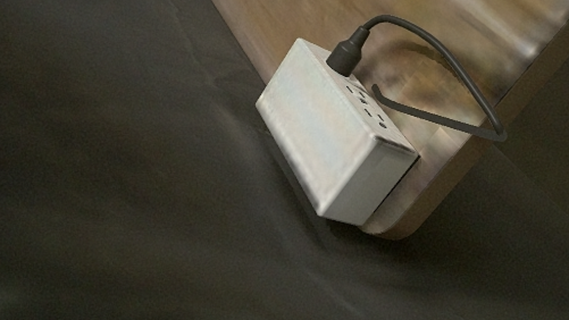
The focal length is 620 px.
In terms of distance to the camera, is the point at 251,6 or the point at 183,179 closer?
the point at 183,179

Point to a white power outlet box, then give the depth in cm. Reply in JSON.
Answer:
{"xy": [364, 168], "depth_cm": 40.4}

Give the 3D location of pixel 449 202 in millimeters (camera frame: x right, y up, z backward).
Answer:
(165, -43, -614)

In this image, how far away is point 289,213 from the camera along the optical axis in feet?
1.412

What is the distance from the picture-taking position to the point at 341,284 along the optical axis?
38.3cm

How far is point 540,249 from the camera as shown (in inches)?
25.52

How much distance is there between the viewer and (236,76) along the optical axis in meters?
0.569

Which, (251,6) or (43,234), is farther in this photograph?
(251,6)

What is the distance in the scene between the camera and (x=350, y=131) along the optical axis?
41.3 centimetres

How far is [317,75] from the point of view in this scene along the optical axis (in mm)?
457

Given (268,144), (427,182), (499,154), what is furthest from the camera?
(499,154)

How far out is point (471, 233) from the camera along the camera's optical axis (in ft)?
1.902

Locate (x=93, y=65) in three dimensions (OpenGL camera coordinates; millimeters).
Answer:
(-127, 63, -414)

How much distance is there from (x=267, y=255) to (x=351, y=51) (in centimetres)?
18.1

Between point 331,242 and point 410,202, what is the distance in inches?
2.46

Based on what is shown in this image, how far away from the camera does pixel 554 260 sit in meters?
0.644

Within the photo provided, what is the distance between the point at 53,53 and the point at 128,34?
0.112 meters

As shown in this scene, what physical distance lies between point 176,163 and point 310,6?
0.847 ft
